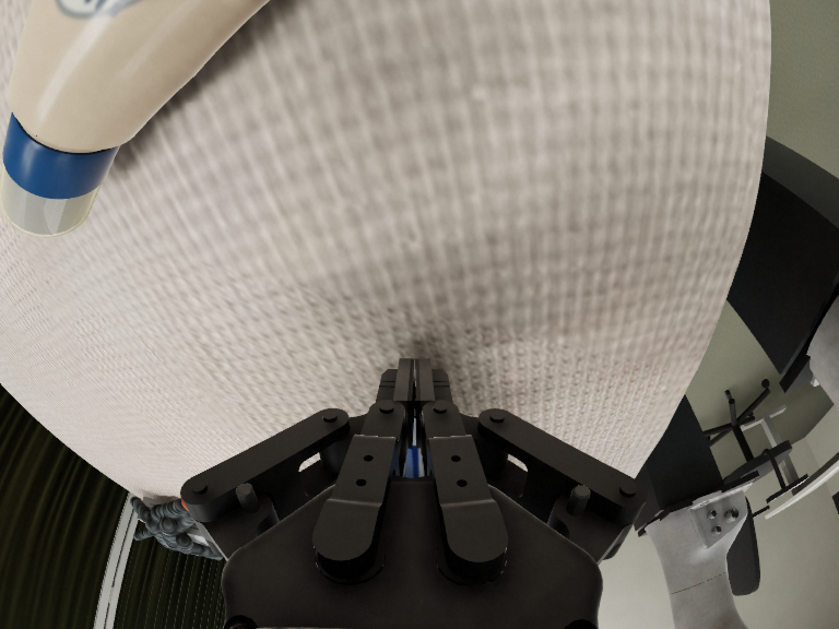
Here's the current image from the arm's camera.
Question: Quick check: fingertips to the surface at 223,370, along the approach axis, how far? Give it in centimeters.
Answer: 2.3 cm

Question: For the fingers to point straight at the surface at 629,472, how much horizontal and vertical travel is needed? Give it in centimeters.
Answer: right: 20.6 cm, down: 16.0 cm

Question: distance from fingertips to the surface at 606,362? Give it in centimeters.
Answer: 10.3 cm

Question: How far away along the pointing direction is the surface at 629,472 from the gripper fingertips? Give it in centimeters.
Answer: 8.5 cm

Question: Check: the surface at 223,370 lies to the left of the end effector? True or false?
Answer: true

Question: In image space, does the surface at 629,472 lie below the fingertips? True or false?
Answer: true

